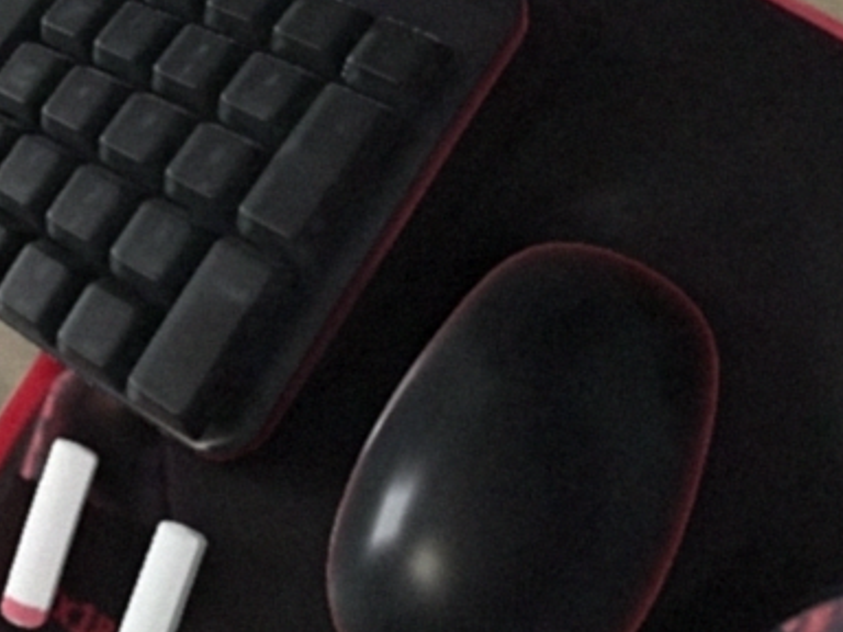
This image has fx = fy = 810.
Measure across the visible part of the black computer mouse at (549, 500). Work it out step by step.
Actual size ≈ 5.5 cm
Opposite edges: (382, 416), (671, 561)
Size in the image = sqrt((671 - 382)^2 + (561 - 416)^2) = 323 px
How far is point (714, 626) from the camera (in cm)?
15.0
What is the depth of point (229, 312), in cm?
14.6
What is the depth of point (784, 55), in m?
0.187
